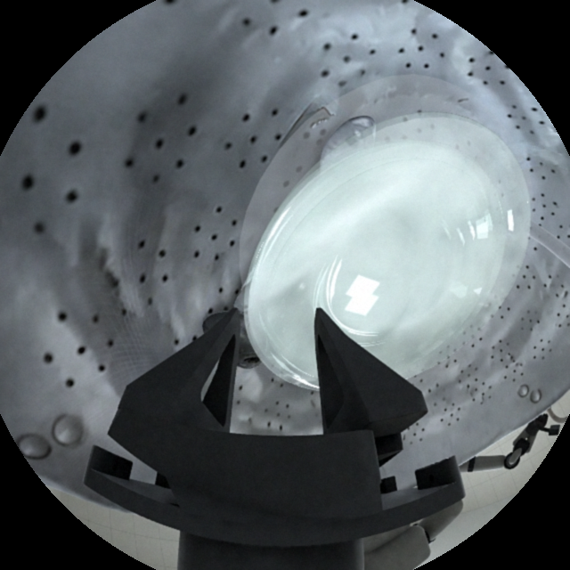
The point at column 335, row 77 is how far from the camera? Round it.
The point at column 335, row 77 sits 7 cm from the camera.
So how much further back is the glass plate @ column 378, row 218 than the point at column 191, row 400, then? Round it.
Taking the point at column 191, row 400 as the reference, the glass plate @ column 378, row 218 is farther away by 5 cm.
Find the depth of the point at column 157, row 293. Round it.
The depth at the point at column 157, row 293 is 9 cm.
what depth is the point at column 191, row 222 at
Round it.
The point at column 191, row 222 is at a depth of 9 cm.
